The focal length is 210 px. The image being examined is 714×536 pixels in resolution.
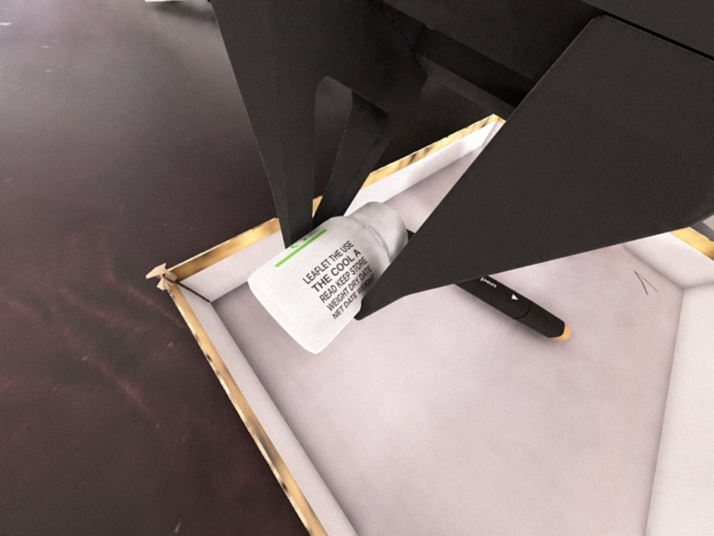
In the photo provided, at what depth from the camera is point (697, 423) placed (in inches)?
4.86

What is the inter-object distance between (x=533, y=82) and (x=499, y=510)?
0.167m

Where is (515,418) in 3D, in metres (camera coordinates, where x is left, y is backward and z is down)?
(-0.089, -0.120, 0.084)

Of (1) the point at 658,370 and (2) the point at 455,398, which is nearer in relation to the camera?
(2) the point at 455,398

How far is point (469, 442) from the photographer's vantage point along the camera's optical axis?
4.37 inches

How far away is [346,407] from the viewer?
10.9 centimetres

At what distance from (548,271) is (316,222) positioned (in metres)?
0.198

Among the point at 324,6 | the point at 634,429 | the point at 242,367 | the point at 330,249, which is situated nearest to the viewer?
the point at 324,6

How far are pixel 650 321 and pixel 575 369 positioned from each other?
0.099m

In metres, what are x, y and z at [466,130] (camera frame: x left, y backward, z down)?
(-0.100, -0.196, -0.126)

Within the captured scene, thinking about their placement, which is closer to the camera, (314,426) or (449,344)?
(314,426)

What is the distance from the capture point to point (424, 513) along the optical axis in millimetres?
95

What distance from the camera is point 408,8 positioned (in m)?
0.036

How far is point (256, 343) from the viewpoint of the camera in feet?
0.380

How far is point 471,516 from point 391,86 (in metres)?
0.175

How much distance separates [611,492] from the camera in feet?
0.365

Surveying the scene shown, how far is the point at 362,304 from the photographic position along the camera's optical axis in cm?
7.0

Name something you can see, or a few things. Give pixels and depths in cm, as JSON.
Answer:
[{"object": "white pill bottle", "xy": [312, 308], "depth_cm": 5.7}, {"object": "black marker", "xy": [544, 320], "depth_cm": 13.6}]
